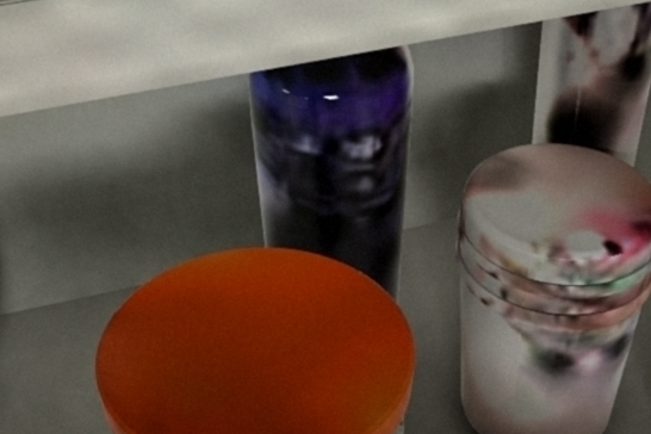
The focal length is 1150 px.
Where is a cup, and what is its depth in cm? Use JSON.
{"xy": [570, 310], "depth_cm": 36.4}
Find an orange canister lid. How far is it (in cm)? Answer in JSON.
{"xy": [322, 334], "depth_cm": 27.9}
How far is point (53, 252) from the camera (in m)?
0.478
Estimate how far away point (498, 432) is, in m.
0.413
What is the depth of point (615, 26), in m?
0.372
